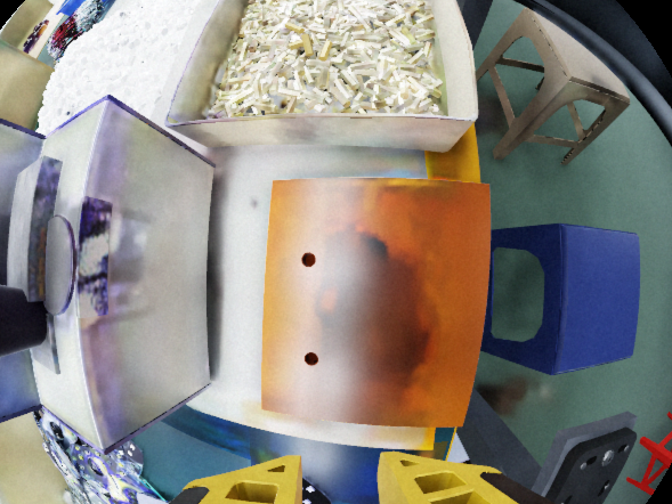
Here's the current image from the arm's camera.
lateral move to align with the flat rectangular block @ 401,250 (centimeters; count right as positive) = 3
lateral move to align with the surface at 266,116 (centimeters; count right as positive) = -3
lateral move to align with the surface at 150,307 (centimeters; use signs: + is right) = -7
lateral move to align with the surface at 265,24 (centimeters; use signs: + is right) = -4
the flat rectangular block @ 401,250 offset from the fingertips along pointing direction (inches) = 2
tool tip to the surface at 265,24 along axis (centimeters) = 7
